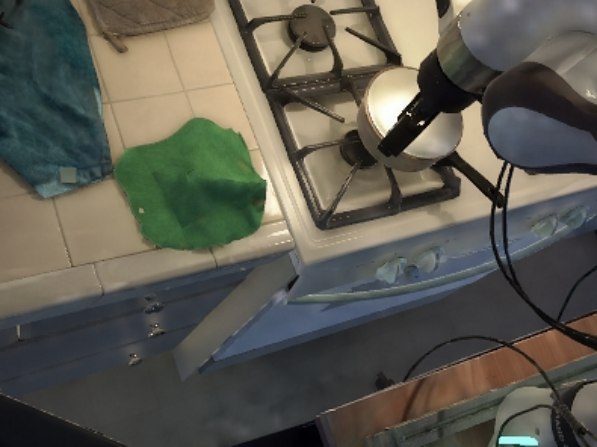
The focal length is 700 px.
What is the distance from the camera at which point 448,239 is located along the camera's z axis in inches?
44.92

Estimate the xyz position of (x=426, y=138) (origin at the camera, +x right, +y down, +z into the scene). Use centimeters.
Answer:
(18.4, -12.3, 102.3)

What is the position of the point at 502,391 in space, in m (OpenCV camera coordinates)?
(0.307, 0.254, 1.065)

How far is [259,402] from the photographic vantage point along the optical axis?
182.9cm

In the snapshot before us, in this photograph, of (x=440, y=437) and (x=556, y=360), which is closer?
(x=440, y=437)

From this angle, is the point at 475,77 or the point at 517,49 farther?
the point at 475,77

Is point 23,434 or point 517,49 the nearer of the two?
point 23,434

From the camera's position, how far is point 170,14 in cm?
104.8

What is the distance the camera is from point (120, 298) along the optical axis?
91.1 cm

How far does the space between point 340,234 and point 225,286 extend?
246 mm

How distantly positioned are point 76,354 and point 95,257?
45.3cm

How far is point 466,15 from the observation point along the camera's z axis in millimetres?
716

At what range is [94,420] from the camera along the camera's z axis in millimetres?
1668

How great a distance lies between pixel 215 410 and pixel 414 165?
1007mm

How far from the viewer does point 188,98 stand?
1.019 metres

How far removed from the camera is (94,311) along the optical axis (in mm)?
991

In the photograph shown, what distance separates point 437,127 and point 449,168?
0.389 ft
